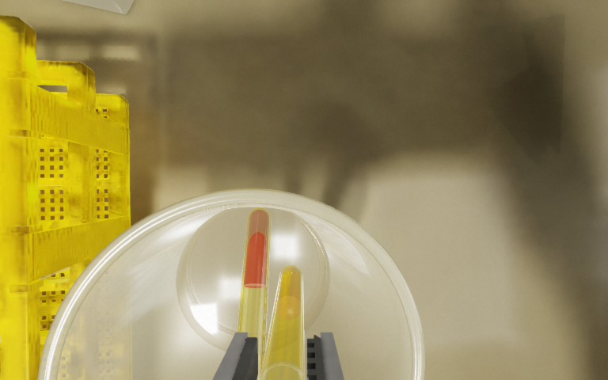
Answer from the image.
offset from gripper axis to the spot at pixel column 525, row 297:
right 148 millimetres; down 29 millimetres
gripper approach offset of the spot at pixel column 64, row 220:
58 millimetres
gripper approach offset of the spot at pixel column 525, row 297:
97 millimetres
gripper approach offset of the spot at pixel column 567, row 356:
99 millimetres
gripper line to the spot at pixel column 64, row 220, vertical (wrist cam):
up 28 millimetres
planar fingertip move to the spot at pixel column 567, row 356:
right 179 millimetres; down 70 millimetres
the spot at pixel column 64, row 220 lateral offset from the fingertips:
left 111 millimetres
